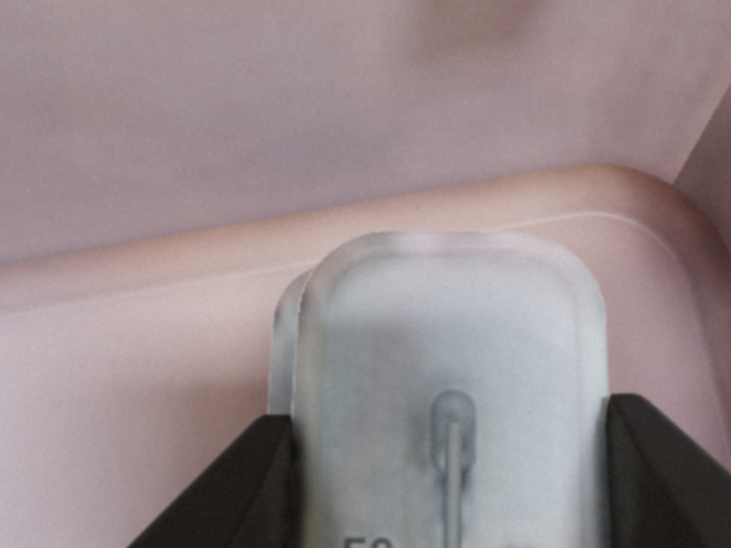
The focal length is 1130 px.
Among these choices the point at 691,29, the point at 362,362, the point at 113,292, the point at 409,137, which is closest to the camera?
the point at 362,362

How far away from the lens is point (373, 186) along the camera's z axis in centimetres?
17.4

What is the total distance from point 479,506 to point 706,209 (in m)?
0.090

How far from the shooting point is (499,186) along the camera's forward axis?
180 millimetres

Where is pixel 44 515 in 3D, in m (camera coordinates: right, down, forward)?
(-0.048, 0.036, 0.175)

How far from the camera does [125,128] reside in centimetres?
14.3

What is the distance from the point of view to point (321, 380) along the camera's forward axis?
0.106 m

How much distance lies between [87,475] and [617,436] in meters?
0.104

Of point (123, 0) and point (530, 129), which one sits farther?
point (530, 129)

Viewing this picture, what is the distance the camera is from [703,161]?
0.538 ft

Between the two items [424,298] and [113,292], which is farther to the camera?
[113,292]

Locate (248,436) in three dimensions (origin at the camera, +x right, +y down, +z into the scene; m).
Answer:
(-0.010, 0.014, 0.098)

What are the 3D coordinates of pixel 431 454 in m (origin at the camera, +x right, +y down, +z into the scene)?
(0.006, 0.016, 0.103)

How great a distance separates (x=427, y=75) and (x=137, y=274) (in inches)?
2.55

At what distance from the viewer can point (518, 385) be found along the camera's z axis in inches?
4.12

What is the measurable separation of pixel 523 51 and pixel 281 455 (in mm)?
67

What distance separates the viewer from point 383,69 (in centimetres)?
13.9

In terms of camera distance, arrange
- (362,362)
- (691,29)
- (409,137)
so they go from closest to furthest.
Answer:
(362,362) < (691,29) < (409,137)

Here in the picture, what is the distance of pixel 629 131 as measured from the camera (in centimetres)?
16.6

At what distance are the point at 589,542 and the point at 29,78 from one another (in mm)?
79

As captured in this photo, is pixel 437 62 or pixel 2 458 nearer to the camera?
pixel 437 62

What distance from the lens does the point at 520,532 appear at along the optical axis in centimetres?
10.0
